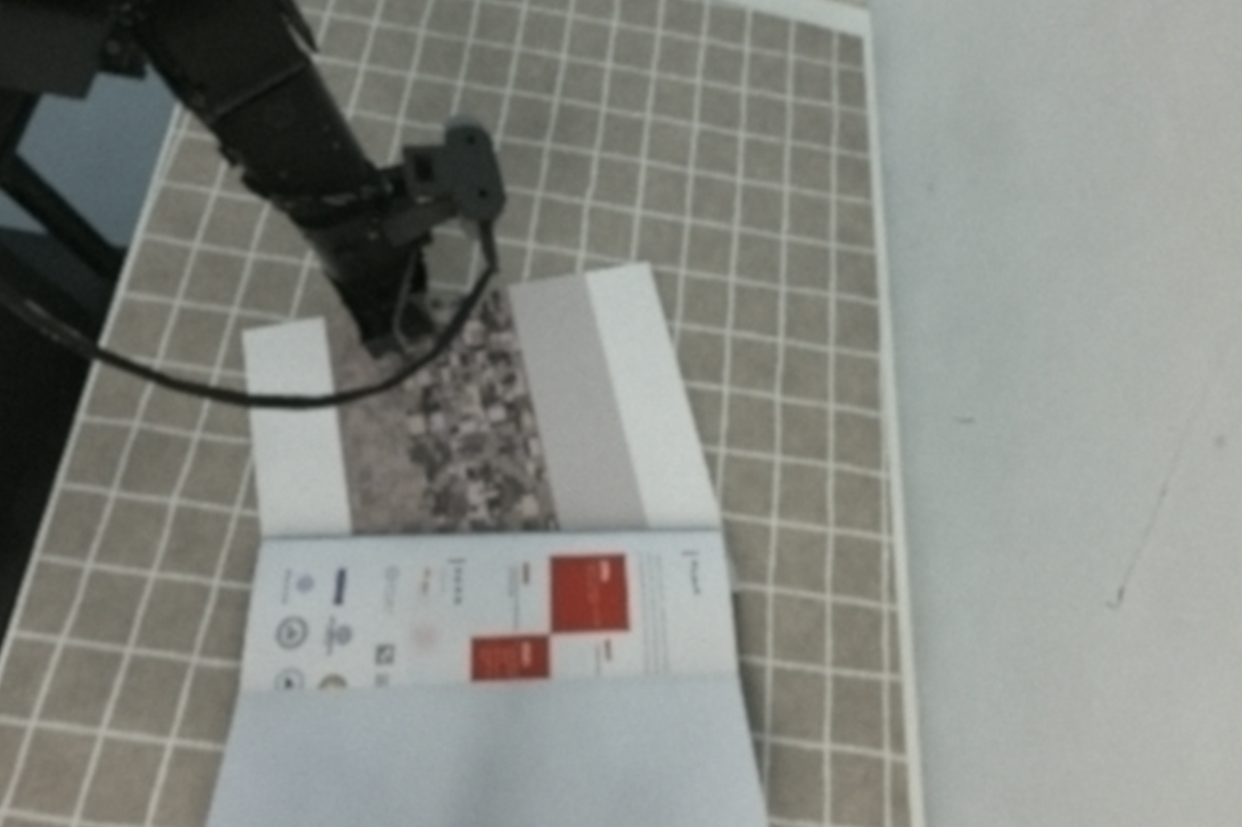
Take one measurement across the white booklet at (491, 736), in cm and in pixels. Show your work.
Physical size ≈ 29.1 cm
Endpoints: (222, 758), (744, 716)
Size in pixels = √((744 − 222)² + (758 − 716)²) = 524 px
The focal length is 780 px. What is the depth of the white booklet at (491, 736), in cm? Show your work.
Distance = focal length × physical size / size in pixels = 780 × 29.1 / 524 = 43.3 cm
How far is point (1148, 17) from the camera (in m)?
0.365
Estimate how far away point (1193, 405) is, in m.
0.318
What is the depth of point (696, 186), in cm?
62.0
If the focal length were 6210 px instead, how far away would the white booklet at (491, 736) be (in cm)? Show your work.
Distance = focal length × physical size / size in pixels = 6210 × 29.1 / 524 = 344.9 cm
